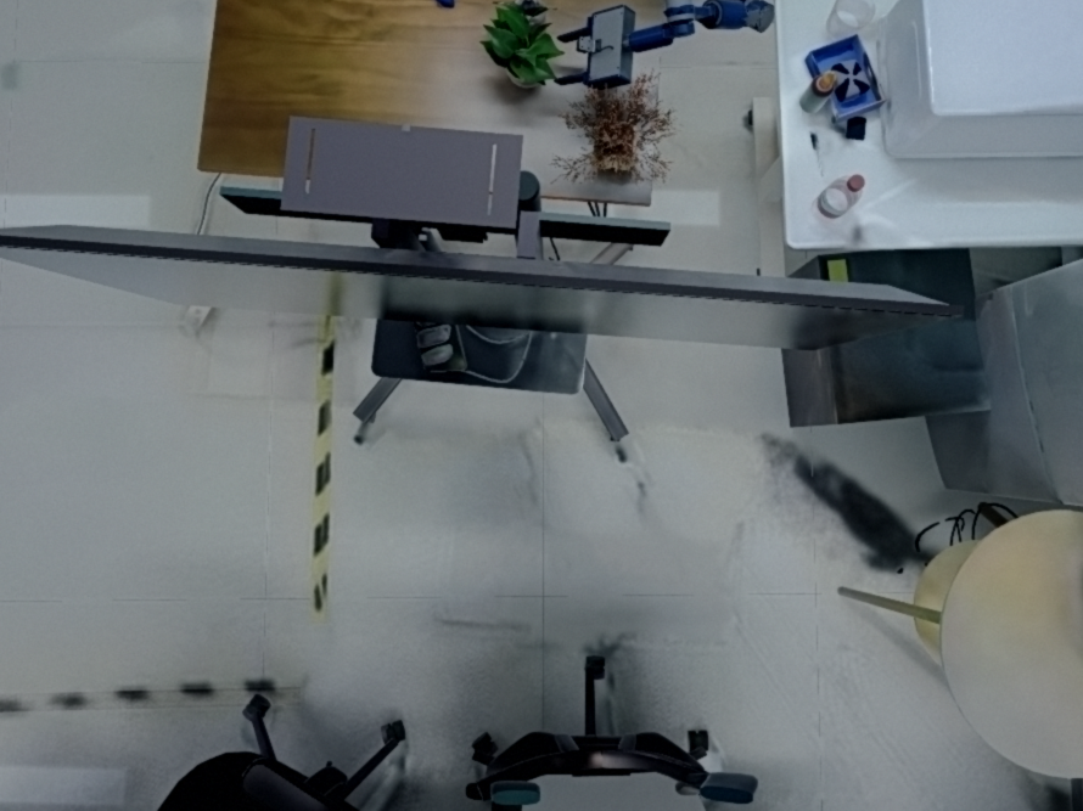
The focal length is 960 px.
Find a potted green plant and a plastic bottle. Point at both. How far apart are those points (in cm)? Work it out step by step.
Potted green plant: pixel (516, 46), depth ~ 201.8 cm
Plastic bottle: pixel (821, 207), depth ~ 206.6 cm
Difference in the image plane ~ 73.5 cm
Depth difference = 206.6 - 201.8 = 4.8 cm
Straight-line distance = sqrt(difference in the image plane**2 + depth difference**2) = sqrt(73.5**2 + 4.8**2) = 73.7 cm
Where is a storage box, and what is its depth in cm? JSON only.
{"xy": [983, 93], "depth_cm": 192.5}
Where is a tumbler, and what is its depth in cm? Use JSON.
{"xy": [841, 24], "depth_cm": 211.0}
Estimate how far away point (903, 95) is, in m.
2.05
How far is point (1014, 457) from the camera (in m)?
2.34
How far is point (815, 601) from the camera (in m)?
2.81
